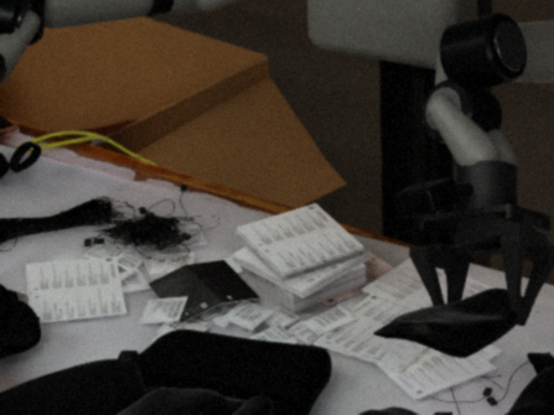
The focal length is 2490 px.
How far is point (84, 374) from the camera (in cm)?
216.6
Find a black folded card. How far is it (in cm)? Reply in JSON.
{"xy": [196, 278], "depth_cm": 246.7}
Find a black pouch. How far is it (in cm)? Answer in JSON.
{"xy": [464, 340], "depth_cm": 208.7}
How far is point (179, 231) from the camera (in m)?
2.538
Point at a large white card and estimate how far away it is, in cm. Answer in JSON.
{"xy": [92, 284], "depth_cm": 246.7}
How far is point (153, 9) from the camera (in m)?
2.666
